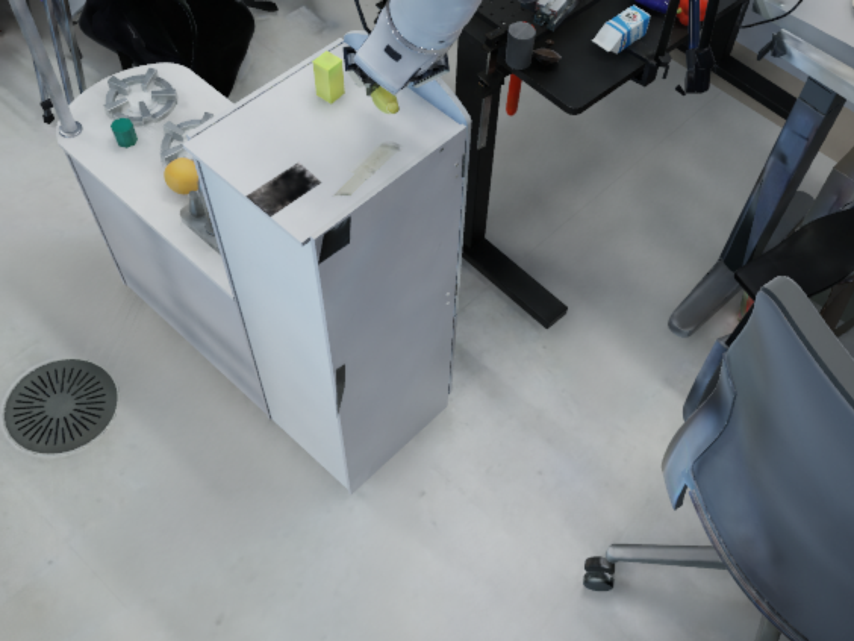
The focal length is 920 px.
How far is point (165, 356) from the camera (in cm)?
201.6
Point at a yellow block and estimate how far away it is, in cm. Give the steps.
Position in the image: (332, 71)
Endpoints: (326, 50), (331, 102)
Span in pixels = √((331 - 326)² + (102 - 50)²) = 52 px
Real span ≈ 7.0 cm
Depth = focal length · real span / span in pixels = 920 · 7.0 / 52 = 123.8 cm
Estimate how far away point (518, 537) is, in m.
1.857
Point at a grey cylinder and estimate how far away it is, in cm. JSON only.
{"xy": [515, 46], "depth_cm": 148.4}
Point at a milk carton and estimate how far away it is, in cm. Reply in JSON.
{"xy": [636, 26], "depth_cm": 154.5}
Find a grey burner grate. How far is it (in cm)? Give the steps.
Position in the image: (158, 103)
Endpoints: (104, 106), (177, 91)
Span in pixels = √((177 - 104)² + (106 - 91)²) = 75 px
Real span ≈ 13.6 cm
Depth = focal length · real span / span in pixels = 920 · 13.6 / 75 = 166.8 cm
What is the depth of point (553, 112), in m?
2.491
